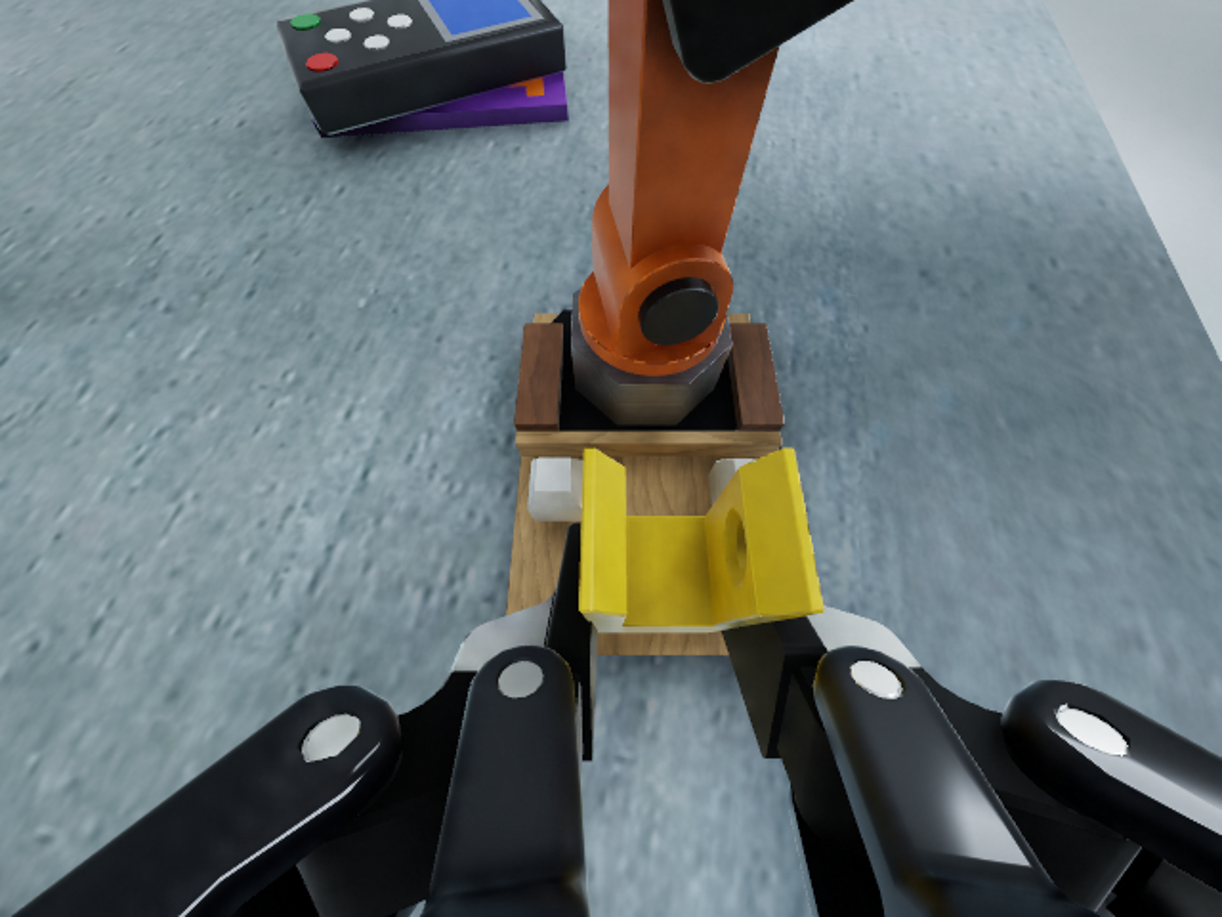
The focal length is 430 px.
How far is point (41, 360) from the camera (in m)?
0.146
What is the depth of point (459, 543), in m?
0.120
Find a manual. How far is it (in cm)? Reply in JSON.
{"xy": [522, 106], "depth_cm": 19.3}
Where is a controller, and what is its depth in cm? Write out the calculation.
Pixel: (522, 41)
Edges: (294, 79), (553, 14)
Apparent size = √((553 − 294)² + (79 − 14)²) = 267 px
Actual size ≈ 11.0 cm
Distance from the camera = focal length × actual size ÷ apparent size = 430 × 11.0 ÷ 267 = 17.7 cm
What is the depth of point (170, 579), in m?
0.116
